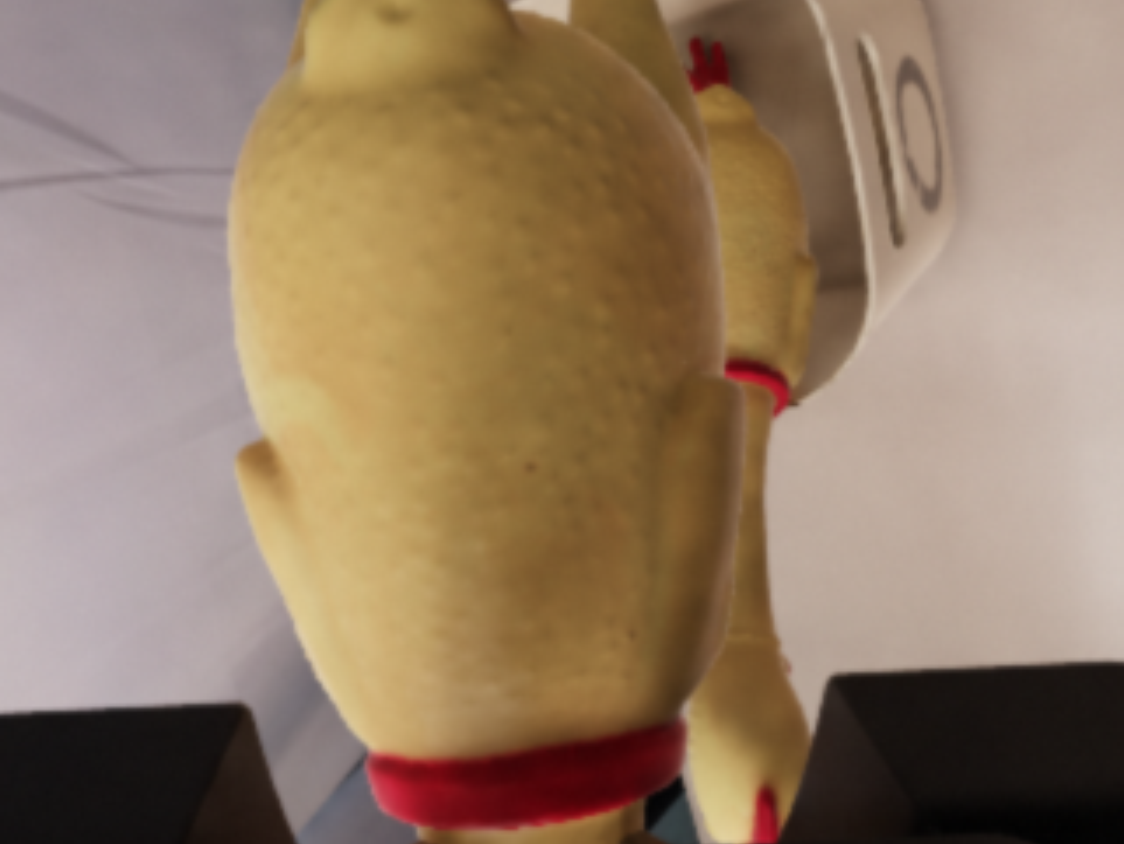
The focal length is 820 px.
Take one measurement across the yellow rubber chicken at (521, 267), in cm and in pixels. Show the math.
True span ≈ 7.3 cm
Endpoints: (231, 277), (720, 261)
Apparent span = sqrt((720 - 231)^2 + (277 - 261)^2) = 489 px
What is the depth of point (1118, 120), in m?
0.332
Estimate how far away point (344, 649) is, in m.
0.122
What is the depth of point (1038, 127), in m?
0.351
